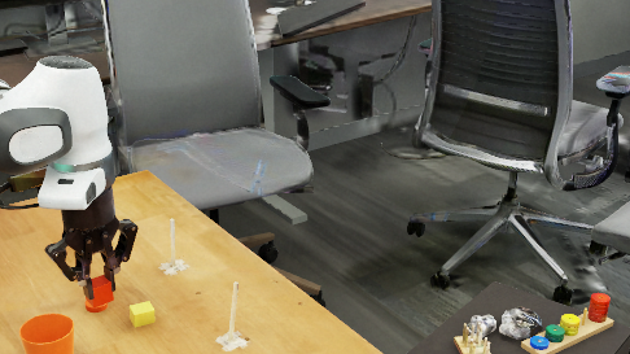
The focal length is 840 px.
**Question:** What's the depth to the point at x=55, y=110? [cm] A rough figure will do.
**Answer:** Roughly 103 centimetres from the viewpoint.

**Question:** How far into the scene is the point at x=95, y=337, counting from the camera? [cm] A rough figure will do.
**Answer:** Maybe 128 centimetres.

**Question:** What distance separates the post at x=228, y=342 from the camera? [cm] A rough figure will do.
**Answer:** Its depth is about 127 centimetres.

